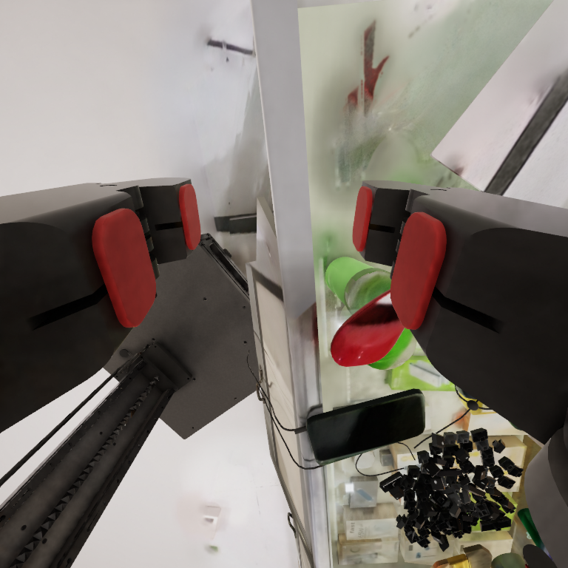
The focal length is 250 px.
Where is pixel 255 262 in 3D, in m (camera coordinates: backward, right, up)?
(-0.479, -0.055, 0.042)

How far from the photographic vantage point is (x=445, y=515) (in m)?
0.40

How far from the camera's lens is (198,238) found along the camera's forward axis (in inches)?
6.00

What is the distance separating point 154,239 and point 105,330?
0.07 metres

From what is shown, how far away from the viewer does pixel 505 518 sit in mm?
425

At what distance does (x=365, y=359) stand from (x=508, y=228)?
1.001 ft

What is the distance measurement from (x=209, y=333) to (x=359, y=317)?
58.7 cm

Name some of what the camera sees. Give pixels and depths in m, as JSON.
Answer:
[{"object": "black smartphone", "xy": [343, 430], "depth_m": 0.356}]

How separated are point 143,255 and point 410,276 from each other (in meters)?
0.09

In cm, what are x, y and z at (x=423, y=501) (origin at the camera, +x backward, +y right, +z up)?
(-38.2, 21.5, -33.5)

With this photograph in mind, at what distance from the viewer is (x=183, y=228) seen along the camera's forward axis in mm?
130

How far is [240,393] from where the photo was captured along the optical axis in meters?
0.84

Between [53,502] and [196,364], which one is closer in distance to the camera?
[53,502]

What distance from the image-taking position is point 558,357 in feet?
0.15

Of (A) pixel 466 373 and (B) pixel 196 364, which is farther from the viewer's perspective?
(B) pixel 196 364

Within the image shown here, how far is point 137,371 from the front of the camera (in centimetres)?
69.8

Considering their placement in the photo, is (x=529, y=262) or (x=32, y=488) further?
(x=32, y=488)

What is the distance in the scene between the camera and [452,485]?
1.314ft
